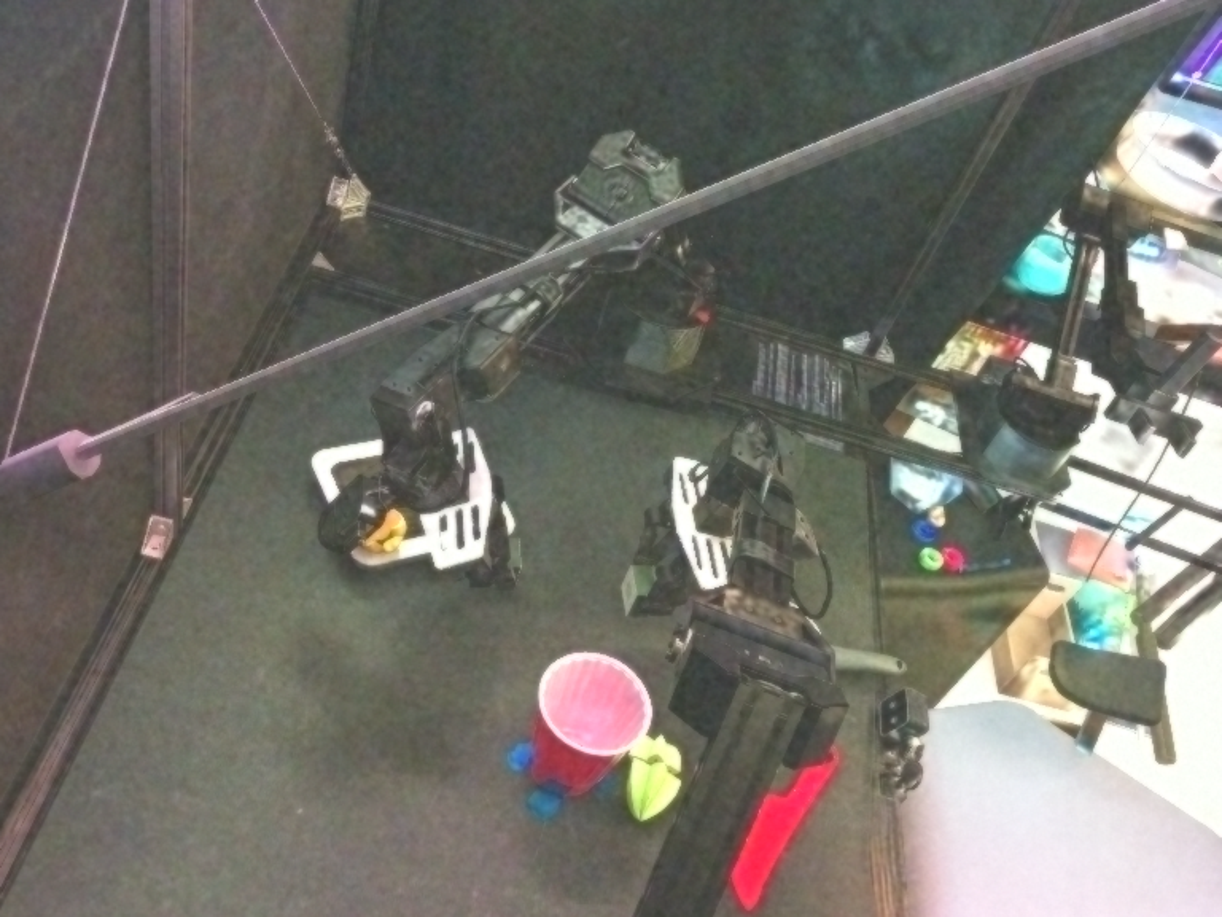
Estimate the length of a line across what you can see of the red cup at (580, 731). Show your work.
Real span ≈ 15.6 cm
Edges: (537, 818), (616, 660)
Span in pixels = √((616 − 537)² + (818 − 660)²) = 177 px
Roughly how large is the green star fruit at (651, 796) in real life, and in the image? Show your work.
Real span ≈ 5.0 cm
Edges: (647, 819), (657, 762)
Span in pixels = √((657 − 647)² + (819 − 762)²) = 58 px
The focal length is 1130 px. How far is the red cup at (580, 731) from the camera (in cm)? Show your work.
Distance from the camera = focal length × real span ÷ span in pixels = 1130 × 15.6 ÷ 177 = 99.6 cm
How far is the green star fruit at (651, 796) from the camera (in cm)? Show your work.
Distance from the camera = focal length × real span ÷ span in pixels = 1130 × 5.0 ÷ 58 = 97.4 cm
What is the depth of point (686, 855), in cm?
65.6
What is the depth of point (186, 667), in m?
1.00
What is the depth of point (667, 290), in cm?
136.6
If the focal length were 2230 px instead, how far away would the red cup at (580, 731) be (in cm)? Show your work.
Distance from the camera = focal length × real span ÷ span in pixels = 2230 × 15.6 ÷ 177 = 196.5 cm
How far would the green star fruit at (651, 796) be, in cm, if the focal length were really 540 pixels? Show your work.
Distance from the camera = focal length × real span ÷ span in pixels = 540 × 5.0 ÷ 58 = 46.6 cm
